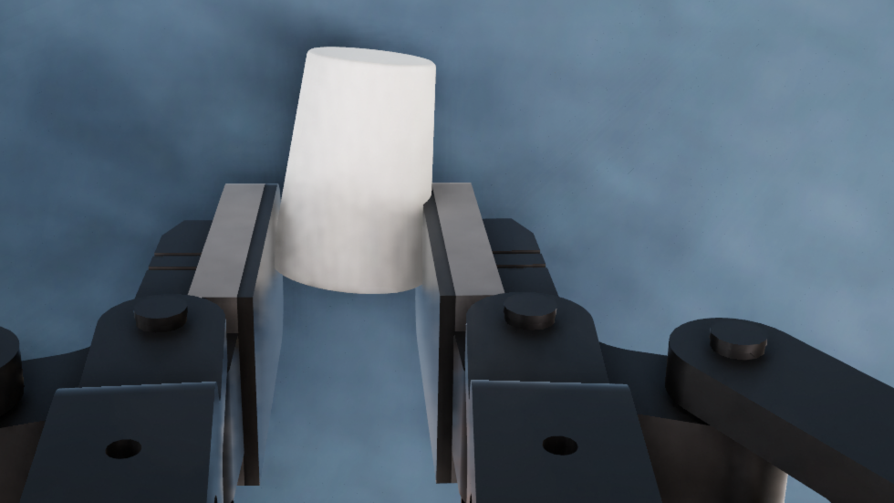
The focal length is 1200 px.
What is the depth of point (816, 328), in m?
0.186
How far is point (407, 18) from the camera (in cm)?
16.8
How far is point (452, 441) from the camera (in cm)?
12.6
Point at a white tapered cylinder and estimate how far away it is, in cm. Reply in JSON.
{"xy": [328, 180], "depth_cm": 14.1}
